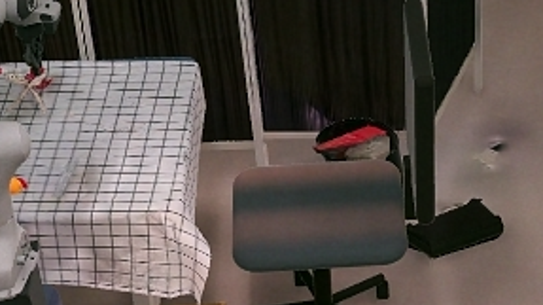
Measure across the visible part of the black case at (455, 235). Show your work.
Physical size ≈ 13.2 cm
Edge pixels: (448, 210), (460, 250)
Size in the image = sqrt((460 - 448)^2 + (250 - 210)^2) = 42 px
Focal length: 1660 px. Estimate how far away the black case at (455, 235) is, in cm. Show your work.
Depth = focal length * physical size / size in the image = 1660 * 13.2 / 42 = 521.7 cm
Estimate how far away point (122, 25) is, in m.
4.986
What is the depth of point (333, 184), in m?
4.606
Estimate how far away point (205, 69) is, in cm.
506.4
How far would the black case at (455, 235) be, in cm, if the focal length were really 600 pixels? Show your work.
Depth = focal length * physical size / size in the image = 600 * 13.2 / 42 = 188.6 cm
